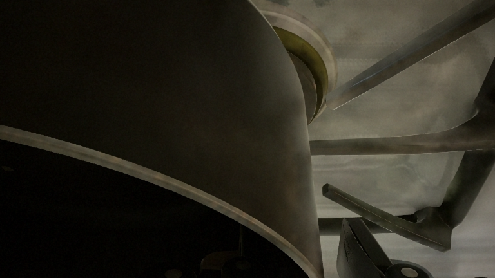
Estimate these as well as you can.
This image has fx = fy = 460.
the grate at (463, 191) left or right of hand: right
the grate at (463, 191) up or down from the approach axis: down
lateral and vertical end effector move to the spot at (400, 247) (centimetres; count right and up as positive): [+9.5, -7.8]
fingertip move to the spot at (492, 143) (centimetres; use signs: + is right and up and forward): [+9.4, +2.4, +4.5]
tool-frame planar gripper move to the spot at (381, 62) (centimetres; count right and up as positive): [+3.3, +6.3]
